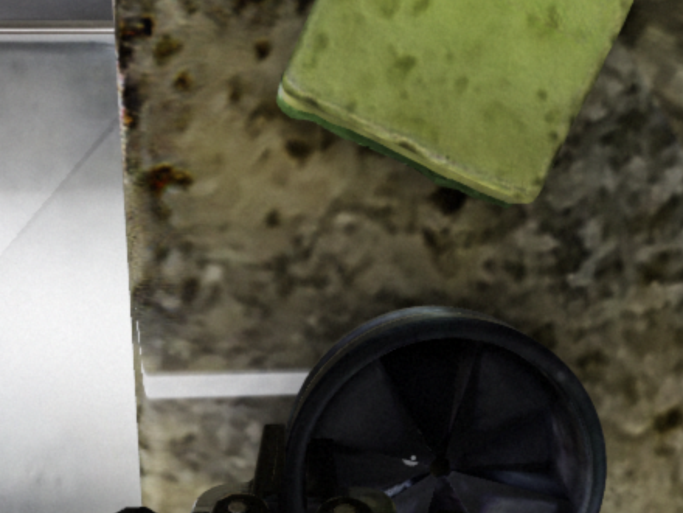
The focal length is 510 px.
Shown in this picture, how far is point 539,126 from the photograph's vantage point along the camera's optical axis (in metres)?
0.131

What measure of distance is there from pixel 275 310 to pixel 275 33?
7.9 centimetres

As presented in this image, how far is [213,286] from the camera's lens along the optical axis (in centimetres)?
15.0

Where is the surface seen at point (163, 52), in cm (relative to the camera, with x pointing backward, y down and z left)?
(-14.0, -5.7, 4.9)

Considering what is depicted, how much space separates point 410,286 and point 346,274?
0.020 meters

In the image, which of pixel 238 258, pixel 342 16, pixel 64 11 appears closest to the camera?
pixel 342 16

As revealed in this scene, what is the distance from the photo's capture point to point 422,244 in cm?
15.4

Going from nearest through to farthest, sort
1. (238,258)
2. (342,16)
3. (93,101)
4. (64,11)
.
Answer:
(342,16) → (238,258) → (64,11) → (93,101)

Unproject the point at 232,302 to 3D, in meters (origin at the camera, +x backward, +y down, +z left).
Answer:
(-0.151, 0.014, 0.033)

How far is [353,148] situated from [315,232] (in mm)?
26

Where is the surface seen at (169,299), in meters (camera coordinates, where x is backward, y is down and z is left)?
(-0.149, 0.013, 0.051)

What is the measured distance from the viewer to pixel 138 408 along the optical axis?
153 millimetres

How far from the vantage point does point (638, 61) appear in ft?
0.499

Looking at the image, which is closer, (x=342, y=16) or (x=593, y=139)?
(x=342, y=16)

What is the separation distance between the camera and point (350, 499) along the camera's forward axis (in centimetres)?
10.4

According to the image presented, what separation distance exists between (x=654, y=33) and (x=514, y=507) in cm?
13.9

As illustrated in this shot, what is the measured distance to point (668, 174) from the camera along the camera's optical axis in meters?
0.157

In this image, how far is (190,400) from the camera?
0.154 metres

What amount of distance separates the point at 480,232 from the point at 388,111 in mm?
49

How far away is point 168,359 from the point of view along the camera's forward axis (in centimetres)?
15.2

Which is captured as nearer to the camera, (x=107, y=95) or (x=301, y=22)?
(x=301, y=22)

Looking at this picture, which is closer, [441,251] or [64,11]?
[441,251]

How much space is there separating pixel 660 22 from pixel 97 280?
28.9 centimetres
